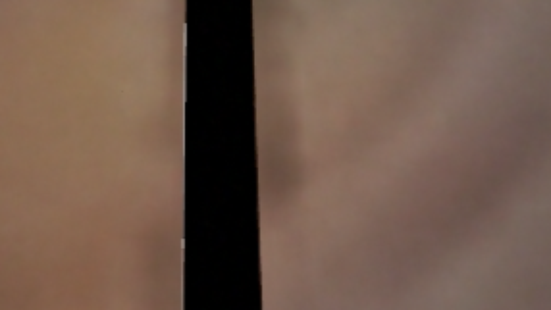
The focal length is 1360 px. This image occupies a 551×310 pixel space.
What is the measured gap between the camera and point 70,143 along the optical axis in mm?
66

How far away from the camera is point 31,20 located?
0.234 feet

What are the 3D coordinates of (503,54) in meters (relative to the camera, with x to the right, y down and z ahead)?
(0.012, -0.005, 0.071)

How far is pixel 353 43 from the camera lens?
2.79 inches

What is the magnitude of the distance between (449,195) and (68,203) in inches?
0.71

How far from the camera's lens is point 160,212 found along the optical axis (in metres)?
0.064

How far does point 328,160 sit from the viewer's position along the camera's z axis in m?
0.066

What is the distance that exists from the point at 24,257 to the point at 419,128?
2.0cm

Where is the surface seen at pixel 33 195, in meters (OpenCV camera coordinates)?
(-0.011, 0.002, 0.064)

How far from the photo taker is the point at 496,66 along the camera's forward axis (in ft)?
0.230

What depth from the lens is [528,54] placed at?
0.071m

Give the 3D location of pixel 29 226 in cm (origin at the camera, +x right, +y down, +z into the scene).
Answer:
(-1.1, 0.3, 6.3)

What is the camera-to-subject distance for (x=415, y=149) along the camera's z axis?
6.7cm

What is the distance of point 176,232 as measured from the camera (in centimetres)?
6.3
